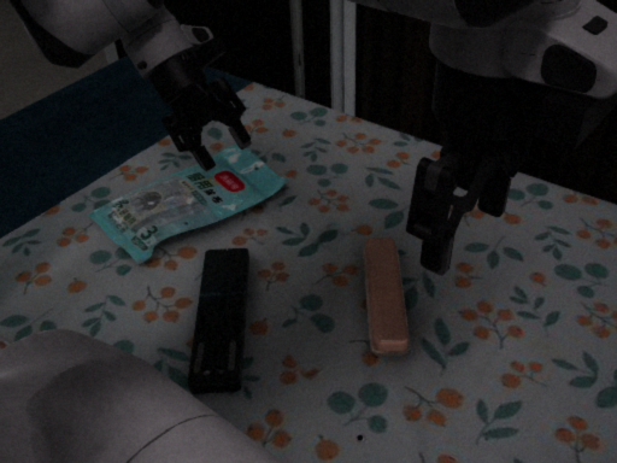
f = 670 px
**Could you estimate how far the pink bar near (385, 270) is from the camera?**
About 897 millimeters from the camera.

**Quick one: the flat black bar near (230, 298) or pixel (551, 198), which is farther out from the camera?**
Farther: pixel (551, 198)

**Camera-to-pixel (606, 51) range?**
I'd say 378 millimeters.

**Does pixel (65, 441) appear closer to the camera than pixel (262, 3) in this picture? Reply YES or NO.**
YES

